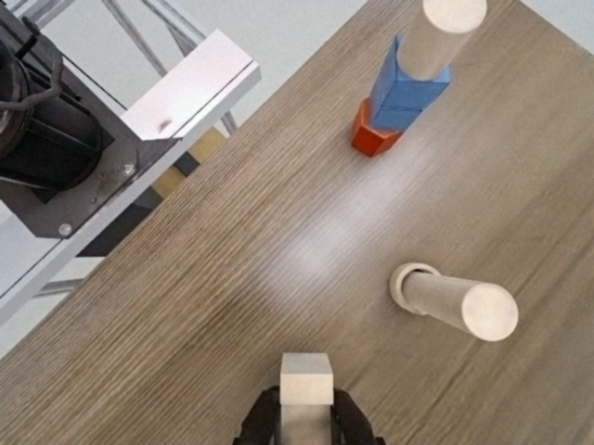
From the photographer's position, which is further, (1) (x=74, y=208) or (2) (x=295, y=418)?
(1) (x=74, y=208)

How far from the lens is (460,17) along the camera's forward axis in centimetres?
11.0

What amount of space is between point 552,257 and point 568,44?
0.213 metres

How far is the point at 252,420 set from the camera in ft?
0.400

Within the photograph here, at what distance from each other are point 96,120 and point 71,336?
19.5 cm

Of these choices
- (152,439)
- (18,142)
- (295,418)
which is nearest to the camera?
(295,418)

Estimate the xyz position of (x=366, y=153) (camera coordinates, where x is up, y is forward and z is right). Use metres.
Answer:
(0.064, 0.229, 0.064)

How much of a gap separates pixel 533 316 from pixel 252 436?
9.73 inches

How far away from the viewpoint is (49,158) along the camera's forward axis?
0.195 meters

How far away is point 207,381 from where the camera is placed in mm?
211

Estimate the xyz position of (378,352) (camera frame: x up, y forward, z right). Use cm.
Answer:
(-11.1, 21.2, 6.9)

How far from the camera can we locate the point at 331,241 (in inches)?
8.83

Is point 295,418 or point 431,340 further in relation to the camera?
point 431,340

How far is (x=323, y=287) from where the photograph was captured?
0.720ft

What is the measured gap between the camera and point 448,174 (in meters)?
0.231

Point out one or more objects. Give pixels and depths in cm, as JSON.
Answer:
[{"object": "tall cream cylinder", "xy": [480, 311], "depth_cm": 13.0}, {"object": "red hexagonal block", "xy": [365, 141], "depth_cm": 21.2}]

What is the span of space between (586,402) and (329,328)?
219 mm

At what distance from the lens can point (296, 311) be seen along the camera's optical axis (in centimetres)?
21.7
